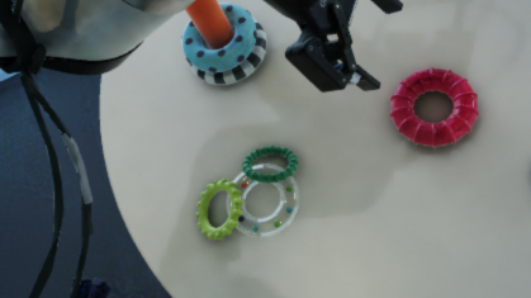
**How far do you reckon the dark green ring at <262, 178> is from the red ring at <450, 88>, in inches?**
9.0 inches

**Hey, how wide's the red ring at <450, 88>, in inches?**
3.6 inches

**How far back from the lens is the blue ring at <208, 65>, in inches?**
27.7 inches

